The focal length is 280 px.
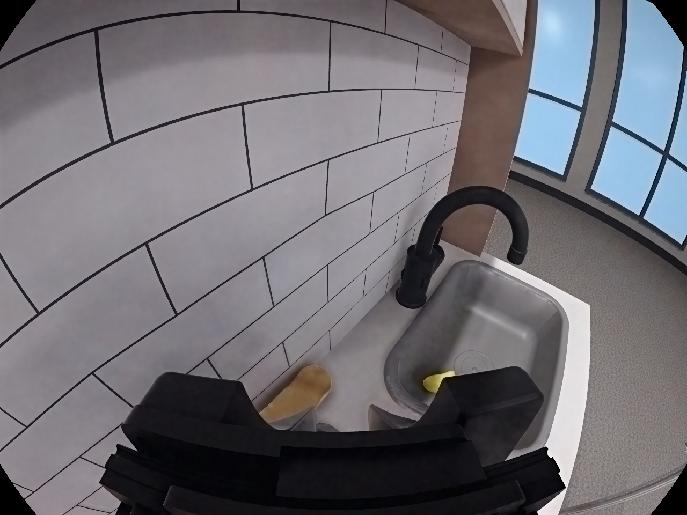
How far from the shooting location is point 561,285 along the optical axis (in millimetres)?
1298

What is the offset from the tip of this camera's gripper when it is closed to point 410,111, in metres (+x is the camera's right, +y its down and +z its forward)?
(0.053, -0.202, 0.047)

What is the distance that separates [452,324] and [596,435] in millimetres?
1096

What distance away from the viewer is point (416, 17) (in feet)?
0.46

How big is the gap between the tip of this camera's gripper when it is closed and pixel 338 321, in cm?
10.4

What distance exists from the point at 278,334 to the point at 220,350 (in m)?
0.05

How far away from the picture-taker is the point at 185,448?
0.03 meters

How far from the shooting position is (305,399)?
0.19 metres

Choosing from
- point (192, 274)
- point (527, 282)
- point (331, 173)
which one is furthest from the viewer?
point (527, 282)

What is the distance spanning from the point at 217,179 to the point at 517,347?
405mm

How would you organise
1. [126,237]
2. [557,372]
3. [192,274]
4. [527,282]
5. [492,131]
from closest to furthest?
1. [126,237]
2. [192,274]
3. [557,372]
4. [492,131]
5. [527,282]

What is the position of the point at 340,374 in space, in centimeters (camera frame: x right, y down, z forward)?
(-0.3, 10.7, 23.6)

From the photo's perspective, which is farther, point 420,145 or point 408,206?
point 408,206

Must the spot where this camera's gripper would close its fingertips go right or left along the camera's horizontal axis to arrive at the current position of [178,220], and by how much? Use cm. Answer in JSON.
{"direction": "left", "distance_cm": 6.0}

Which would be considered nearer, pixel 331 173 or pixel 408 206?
pixel 331 173

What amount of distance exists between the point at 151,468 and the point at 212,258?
0.09 metres

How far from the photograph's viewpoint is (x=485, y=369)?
0.30 meters

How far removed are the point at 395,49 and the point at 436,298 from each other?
0.837 feet

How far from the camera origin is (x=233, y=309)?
0.429 feet

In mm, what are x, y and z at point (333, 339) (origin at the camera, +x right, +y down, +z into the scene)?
(-9, 77, 251)

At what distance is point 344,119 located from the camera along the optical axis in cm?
13.7

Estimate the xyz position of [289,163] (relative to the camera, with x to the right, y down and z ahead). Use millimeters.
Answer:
(-25, -43, 122)

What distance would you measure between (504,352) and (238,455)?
386mm

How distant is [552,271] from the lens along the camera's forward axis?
1398mm

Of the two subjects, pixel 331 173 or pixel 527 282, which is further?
pixel 527 282

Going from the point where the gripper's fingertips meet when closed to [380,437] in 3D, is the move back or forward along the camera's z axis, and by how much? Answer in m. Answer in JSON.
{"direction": "back", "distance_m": 0.108}

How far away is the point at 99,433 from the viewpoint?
0.08 meters
